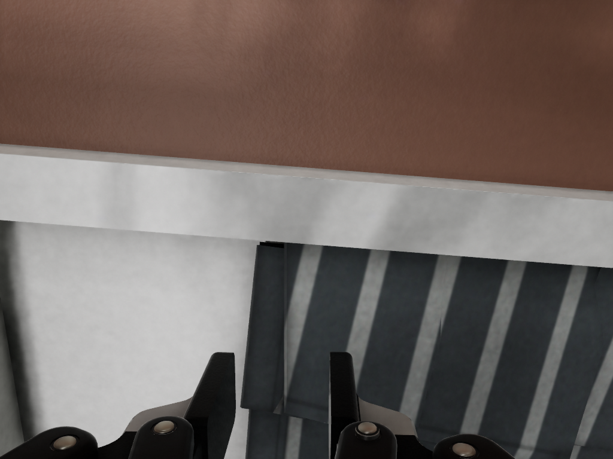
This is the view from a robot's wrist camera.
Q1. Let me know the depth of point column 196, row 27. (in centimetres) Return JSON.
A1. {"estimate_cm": 20.6}

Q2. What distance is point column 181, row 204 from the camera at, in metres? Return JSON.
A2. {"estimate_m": 0.170}

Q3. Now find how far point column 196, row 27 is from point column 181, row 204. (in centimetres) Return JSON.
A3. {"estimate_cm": 7.6}

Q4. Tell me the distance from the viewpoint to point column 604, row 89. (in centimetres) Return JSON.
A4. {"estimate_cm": 21.0}

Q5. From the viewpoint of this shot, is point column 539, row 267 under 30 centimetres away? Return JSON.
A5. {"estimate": true}

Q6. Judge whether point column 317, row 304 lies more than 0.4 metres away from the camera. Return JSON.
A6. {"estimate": false}

